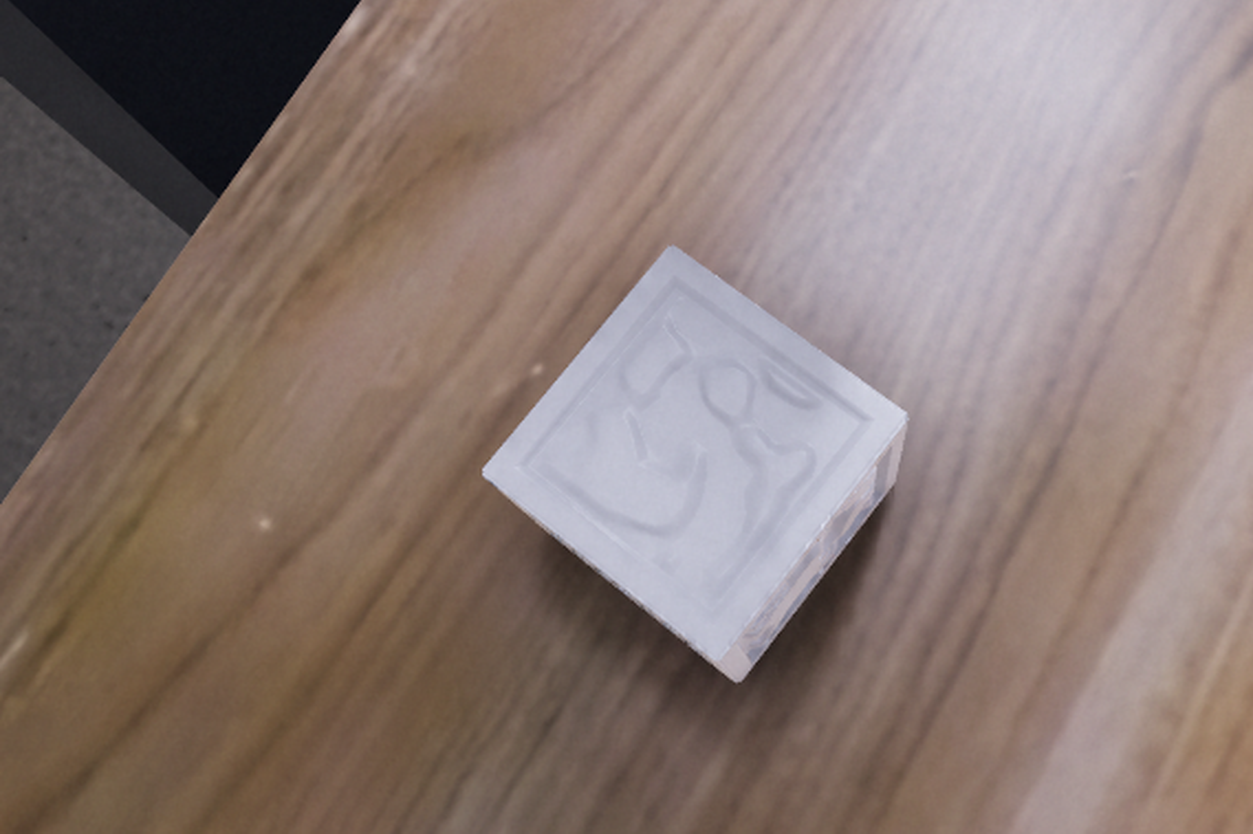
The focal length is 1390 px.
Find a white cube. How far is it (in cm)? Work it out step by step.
Position in the image: (694, 403)
Endpoints: (608, 580), (801, 338)
Apparent size = √((801 - 608)² + (580 - 338)²) = 310 px
Real size ≈ 5.2 cm
Depth = focal length × real size / apparent size = 1390 × 5.2 / 310 = 23.3 cm
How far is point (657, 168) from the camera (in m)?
0.305
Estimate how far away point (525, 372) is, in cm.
29.5
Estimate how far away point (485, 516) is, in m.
0.288
